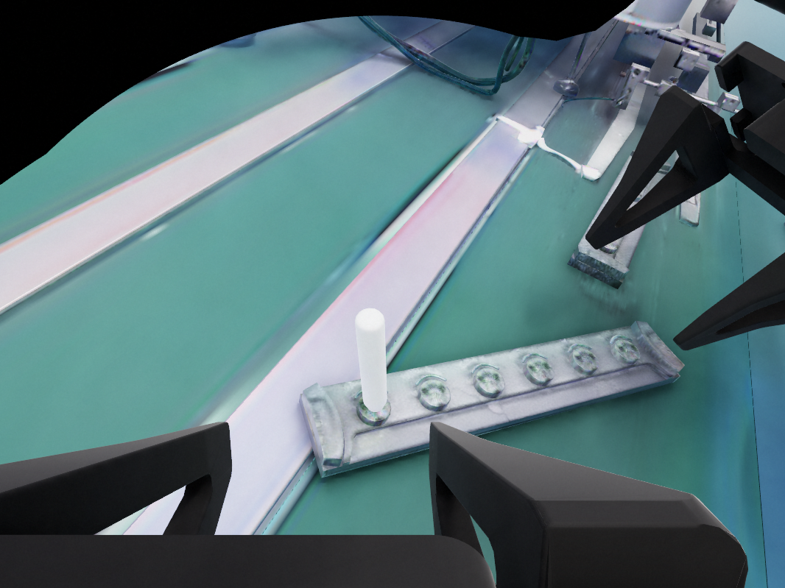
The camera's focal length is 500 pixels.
To aim straight at the surface at (268, 463), how far up or down in the gripper frame should the gripper travel? Reply in plain English.
Moving 0.053 m down aligns it.
You're looking through the wrist camera. How would you move to aim straight at the surface at (744, 295)? Reply in plain English.
About 0.157 m right and 0.020 m up.
Tell me which way, left or right, the TCP should go for the grey metal bar at (470, 406). Reply in plain English.
Right, no doubt.
Required end-effector translation to the surface at (403, 225)? Reply in plain English.
0.029 m right, 0.033 m up and 0.241 m forward, relative to the hand.
